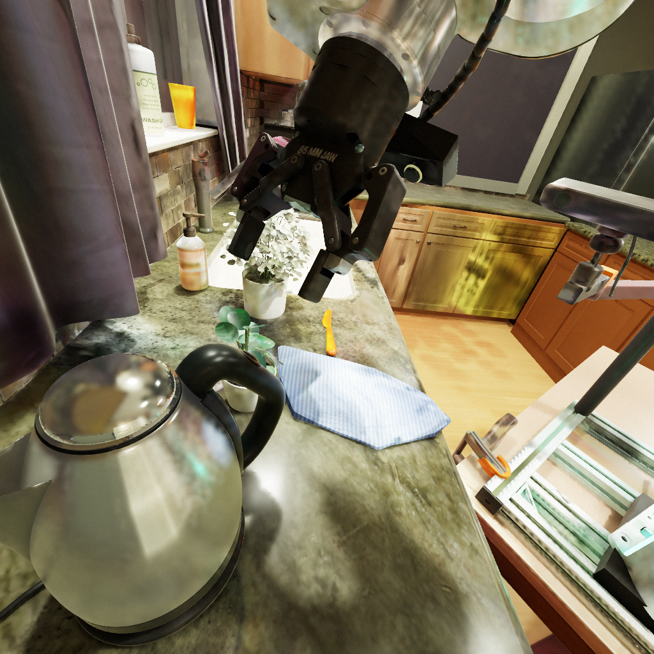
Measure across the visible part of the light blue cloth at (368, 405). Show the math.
Real span ≈ 27.3 cm
Edge pixels: (277, 371), (438, 432)
Apparent span = √((438 - 277)² + (432 - 371)²) = 172 px
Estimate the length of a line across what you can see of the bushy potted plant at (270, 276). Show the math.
Real span ≈ 23.2 cm
Edge pixels: (252, 317), (298, 216)
Apparent span = √((298 - 252)² + (317 - 216)²) = 111 px
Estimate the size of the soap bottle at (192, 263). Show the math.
Real span ≈ 12.3 cm
Edge pixels: (190, 237), (195, 290)
Apparent span = √((195 - 190)² + (290 - 237)²) = 53 px
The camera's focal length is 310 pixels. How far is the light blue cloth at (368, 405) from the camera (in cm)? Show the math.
Depth = focal length × real span / apparent span = 310 × 27.3 / 172 = 49.2 cm
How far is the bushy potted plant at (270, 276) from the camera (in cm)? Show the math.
Depth = focal length × real span / apparent span = 310 × 23.2 / 111 = 64.8 cm
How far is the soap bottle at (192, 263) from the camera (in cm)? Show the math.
Depth = focal length × real span / apparent span = 310 × 12.3 / 53 = 71.9 cm
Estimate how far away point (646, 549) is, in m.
0.430
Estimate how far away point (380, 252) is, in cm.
22.1
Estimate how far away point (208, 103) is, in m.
1.287
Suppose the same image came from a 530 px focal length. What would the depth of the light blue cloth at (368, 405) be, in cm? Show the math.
Depth = focal length × real span / apparent span = 530 × 27.3 / 172 = 84.1 cm
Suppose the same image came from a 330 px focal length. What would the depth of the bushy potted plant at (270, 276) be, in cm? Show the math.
Depth = focal length × real span / apparent span = 330 × 23.2 / 111 = 69.0 cm
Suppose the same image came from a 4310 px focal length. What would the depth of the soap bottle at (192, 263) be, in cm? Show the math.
Depth = focal length × real span / apparent span = 4310 × 12.3 / 53 = 1000.2 cm
